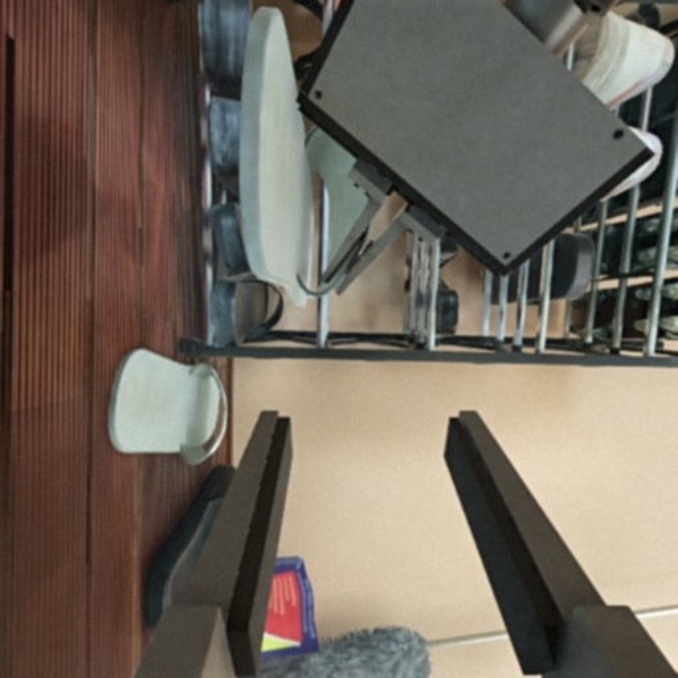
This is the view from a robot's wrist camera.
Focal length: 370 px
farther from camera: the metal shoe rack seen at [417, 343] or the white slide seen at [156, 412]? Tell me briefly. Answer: The metal shoe rack, it's more distant.
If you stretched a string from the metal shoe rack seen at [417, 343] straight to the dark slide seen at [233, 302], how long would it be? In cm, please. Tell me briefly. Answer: 26.0 centimetres
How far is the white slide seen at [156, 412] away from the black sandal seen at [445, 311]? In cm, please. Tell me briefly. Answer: They're about 35.4 centimetres apart.
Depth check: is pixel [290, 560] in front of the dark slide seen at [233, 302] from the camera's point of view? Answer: No.
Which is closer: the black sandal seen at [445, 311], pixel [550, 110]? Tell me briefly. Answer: Closer: pixel [550, 110]
